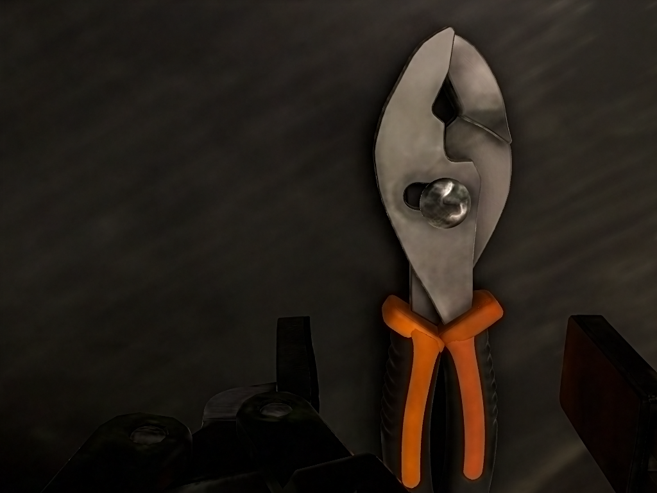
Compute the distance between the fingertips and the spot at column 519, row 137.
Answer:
Roughly 6.7 centimeters.
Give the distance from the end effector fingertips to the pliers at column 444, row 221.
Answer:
Roughly 3.9 centimeters.
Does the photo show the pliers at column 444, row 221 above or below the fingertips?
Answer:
Above.
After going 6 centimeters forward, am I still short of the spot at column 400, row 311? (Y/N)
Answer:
N.
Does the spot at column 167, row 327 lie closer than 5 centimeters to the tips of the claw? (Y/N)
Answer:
N.
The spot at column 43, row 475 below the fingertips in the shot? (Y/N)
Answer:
Y.
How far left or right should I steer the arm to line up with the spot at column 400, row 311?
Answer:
0.3 centimeters left.
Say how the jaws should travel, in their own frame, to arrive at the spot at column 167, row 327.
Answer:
6.5 centimeters left; 1.4 centimeters down; 4.8 centimeters forward.
